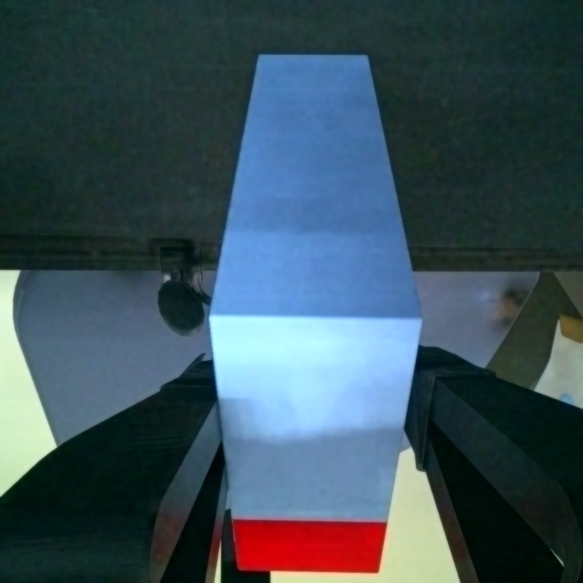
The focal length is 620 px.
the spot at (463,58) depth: 26cm
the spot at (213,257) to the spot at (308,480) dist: 20cm
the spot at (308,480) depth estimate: 12cm
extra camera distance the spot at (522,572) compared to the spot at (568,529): 3cm
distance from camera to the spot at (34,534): 7cm
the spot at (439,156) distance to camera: 29cm
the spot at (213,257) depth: 32cm
